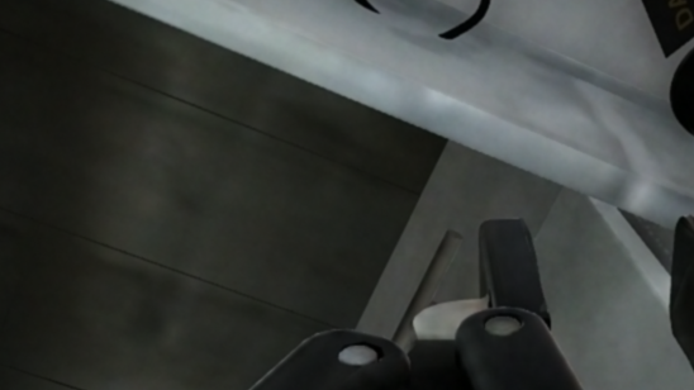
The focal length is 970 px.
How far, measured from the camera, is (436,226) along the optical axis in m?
0.655

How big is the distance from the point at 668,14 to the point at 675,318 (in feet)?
0.812

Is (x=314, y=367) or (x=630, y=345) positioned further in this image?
(x=630, y=345)

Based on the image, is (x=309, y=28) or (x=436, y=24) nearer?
(x=309, y=28)

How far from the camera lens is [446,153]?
2.283 feet

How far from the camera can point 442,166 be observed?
0.693m

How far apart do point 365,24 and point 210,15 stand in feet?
0.197

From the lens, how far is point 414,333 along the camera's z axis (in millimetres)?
133

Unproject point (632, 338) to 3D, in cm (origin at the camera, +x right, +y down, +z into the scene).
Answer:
(10.6, 5.4, 35.8)

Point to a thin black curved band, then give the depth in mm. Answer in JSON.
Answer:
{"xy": [454, 34], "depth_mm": 369}

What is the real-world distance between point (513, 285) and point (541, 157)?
206 millimetres

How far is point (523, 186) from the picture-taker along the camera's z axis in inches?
20.75

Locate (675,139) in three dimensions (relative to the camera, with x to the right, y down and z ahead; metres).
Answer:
(0.132, -0.022, 0.384)

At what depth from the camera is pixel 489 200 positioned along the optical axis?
1.875ft

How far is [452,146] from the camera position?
688 mm

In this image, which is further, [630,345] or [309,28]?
[630,345]

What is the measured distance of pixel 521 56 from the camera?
0.387m

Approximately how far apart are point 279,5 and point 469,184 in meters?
0.313
